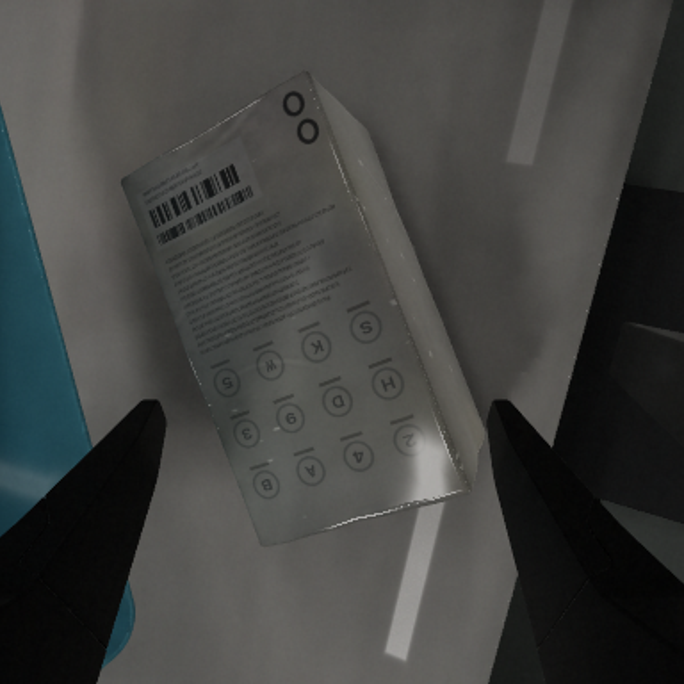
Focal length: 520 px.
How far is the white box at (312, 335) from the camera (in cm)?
20.1
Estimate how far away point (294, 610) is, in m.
0.311
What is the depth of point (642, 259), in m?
0.895
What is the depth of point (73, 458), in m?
0.214
